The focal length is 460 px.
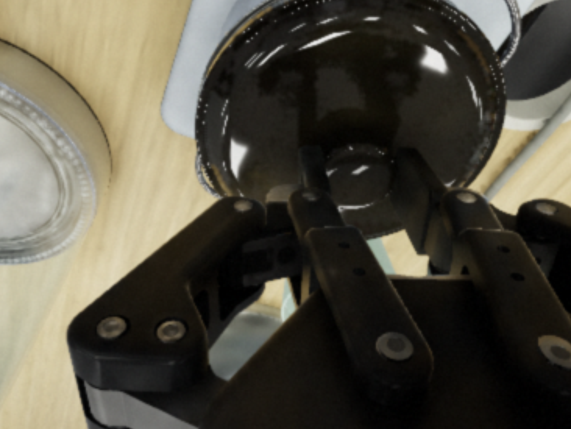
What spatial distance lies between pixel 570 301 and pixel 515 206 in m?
0.237

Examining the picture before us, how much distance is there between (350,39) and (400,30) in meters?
0.016

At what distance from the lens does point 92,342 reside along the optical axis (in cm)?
7.7

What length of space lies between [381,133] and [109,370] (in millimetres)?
128

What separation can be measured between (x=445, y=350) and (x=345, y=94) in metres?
0.102

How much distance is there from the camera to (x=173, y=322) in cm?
8.1

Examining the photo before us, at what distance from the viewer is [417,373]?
0.070 m

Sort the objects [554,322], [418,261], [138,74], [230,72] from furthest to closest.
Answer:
[418,261] > [138,74] > [230,72] > [554,322]

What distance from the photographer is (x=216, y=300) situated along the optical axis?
10.8cm

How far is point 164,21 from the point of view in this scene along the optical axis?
0.790 ft

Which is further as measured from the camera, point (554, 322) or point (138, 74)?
point (138, 74)

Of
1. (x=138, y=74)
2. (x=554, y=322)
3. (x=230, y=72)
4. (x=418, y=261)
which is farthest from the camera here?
(x=418, y=261)

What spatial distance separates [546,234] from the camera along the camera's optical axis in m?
0.117

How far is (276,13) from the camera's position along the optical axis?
0.148 metres

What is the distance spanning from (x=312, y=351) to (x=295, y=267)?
0.154 ft

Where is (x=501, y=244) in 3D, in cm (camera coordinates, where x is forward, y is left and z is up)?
(9.9, -4.5, -0.6)

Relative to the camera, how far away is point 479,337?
85 mm

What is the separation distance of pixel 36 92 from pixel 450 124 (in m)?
0.206

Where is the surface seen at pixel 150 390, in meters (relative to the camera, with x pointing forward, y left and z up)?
(0.079, 0.023, -0.029)

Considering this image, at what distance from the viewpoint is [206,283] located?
0.102 metres

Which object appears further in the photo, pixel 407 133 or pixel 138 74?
pixel 138 74

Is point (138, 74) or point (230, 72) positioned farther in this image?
point (138, 74)

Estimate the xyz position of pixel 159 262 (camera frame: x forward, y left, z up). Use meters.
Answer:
(0.096, 0.026, -0.010)
